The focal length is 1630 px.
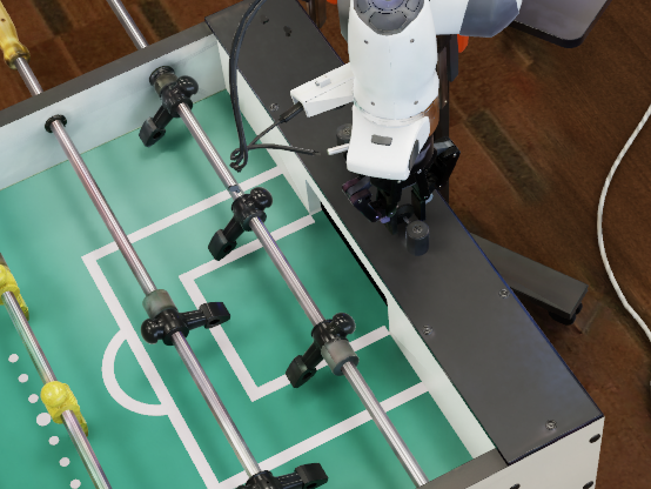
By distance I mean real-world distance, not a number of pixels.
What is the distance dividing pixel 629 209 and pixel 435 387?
1.178 m

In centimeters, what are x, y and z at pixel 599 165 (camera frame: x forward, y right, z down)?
(297.2, 49.8, -14.4)

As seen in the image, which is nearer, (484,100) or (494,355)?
(494,355)

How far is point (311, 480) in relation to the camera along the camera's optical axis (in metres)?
1.734

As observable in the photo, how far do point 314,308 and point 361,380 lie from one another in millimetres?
109

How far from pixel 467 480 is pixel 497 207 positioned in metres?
1.301

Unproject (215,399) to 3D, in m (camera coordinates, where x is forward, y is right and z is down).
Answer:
(1.786, -0.121, 0.170)

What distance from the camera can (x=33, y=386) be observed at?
1.910 metres

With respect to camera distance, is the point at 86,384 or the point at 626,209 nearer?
the point at 86,384

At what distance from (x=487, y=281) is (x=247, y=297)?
0.313 m

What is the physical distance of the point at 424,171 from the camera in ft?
5.834

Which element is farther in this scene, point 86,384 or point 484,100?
point 484,100

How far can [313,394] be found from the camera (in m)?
1.877

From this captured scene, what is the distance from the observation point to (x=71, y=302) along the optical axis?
1.975m

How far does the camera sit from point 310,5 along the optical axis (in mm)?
2322

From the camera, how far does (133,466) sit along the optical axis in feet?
6.033

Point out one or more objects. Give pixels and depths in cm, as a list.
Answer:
- attack rod [52,393]: 177.3 cm
- foosball rod [172,92]: 203.7 cm
- defence rod [163,322]: 183.9 cm

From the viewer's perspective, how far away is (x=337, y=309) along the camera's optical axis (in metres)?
1.941
